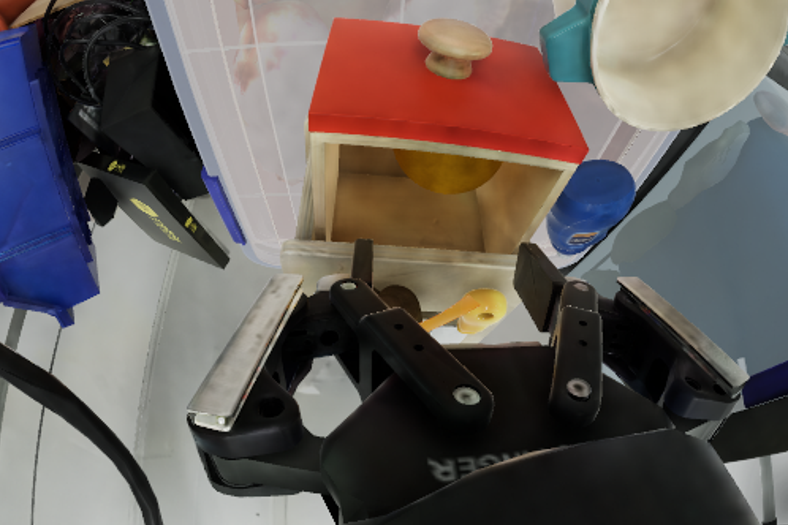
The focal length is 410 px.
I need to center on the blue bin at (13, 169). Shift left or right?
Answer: The answer is left.
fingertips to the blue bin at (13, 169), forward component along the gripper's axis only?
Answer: 13.4 cm ahead.
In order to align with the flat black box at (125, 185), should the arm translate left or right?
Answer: I'd say left.
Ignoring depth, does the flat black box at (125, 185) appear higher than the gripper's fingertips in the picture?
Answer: Yes.
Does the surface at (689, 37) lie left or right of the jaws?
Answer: Should be right.
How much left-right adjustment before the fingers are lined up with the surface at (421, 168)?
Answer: For the surface at (421, 168): 0.6 cm to the left.
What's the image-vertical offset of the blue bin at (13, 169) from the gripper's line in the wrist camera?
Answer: Around 3.6 cm up, I think.
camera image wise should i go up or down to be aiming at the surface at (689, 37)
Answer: Up, toward the surface at (689, 37).
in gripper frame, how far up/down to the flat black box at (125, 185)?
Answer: The TCP, moving up or down in the gripper's own frame to center on the flat black box at (125, 185), needs to go 2.3 cm down.
